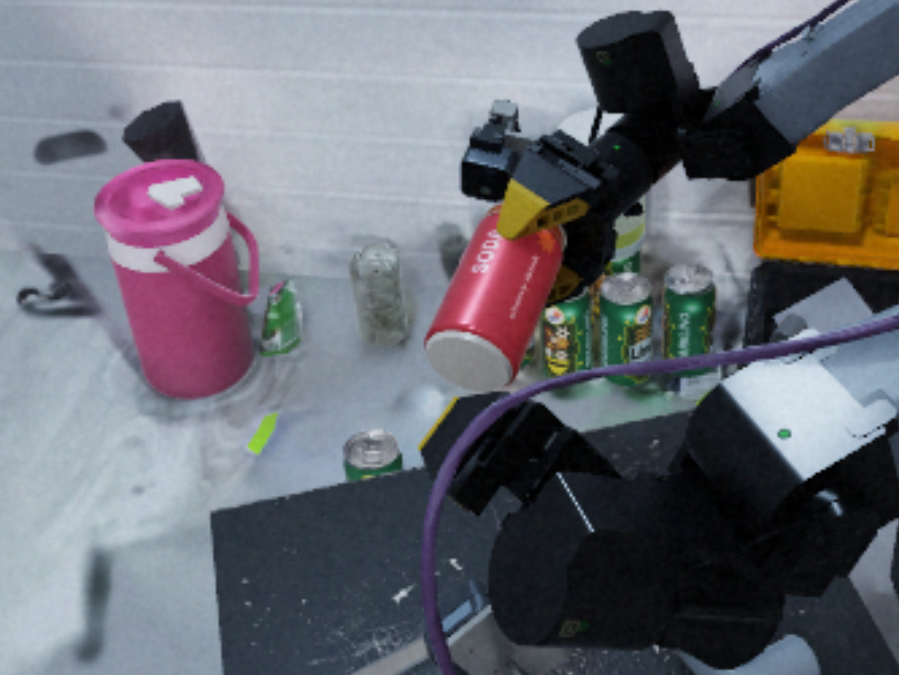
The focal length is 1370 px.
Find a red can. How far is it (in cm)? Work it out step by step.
Pixel: (511, 287)
Opposite edges: (458, 385), (521, 237)
Size in pixels = √((521 - 458)² + (385 - 237)²) = 161 px
Real size ≈ 11.3 cm
Distance = focal length × real size / size in pixels = 1370 × 11.3 / 161 = 96.2 cm
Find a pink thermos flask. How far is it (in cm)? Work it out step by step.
Pixel: (168, 301)
Opposite edges: (130, 321), (259, 291)
Size in pixels = √((259 - 130)² + (321 - 291)²) = 132 px
Real size ≈ 14.8 cm
Distance = focal length × real size / size in pixels = 1370 × 14.8 / 132 = 153.6 cm
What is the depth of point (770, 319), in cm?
148.5
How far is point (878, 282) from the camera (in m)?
1.457
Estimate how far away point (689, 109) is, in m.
1.034
